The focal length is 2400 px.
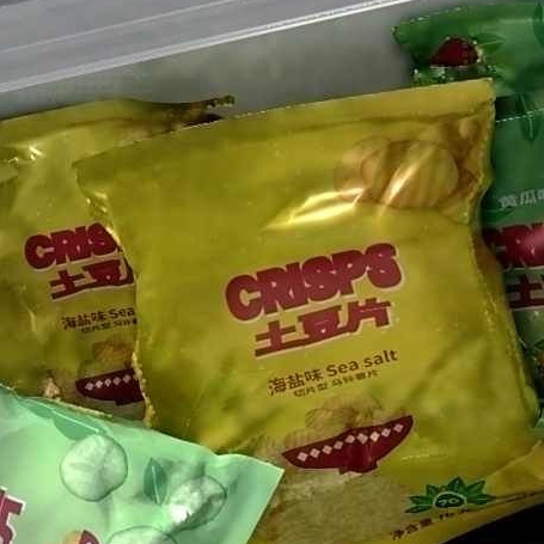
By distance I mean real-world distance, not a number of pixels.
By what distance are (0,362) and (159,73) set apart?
0.155 m

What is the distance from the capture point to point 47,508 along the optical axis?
3.191ft

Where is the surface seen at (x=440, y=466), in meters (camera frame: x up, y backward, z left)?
(-0.087, -1.069, -0.075)

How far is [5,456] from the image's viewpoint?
0.961 meters

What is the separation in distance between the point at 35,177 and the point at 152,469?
0.211 meters

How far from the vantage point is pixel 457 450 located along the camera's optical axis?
1064 mm

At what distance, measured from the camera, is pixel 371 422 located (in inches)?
41.67

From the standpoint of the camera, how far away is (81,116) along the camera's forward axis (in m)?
1.142

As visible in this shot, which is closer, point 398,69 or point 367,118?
point 367,118

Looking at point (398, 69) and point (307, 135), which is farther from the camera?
point (398, 69)

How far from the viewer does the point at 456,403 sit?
3.454ft

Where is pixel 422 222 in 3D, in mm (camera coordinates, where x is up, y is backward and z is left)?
(21, -1031, -65)

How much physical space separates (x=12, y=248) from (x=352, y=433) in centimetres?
18.9

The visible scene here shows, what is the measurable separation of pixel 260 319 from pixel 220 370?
28 mm

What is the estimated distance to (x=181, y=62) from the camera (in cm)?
112.5

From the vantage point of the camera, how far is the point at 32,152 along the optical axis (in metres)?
1.140

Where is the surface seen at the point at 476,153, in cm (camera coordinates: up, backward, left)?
(5.1, -104.0, -8.8)

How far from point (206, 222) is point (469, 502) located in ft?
0.587

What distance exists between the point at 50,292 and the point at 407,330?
18.4cm

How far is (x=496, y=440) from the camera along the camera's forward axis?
1061 mm
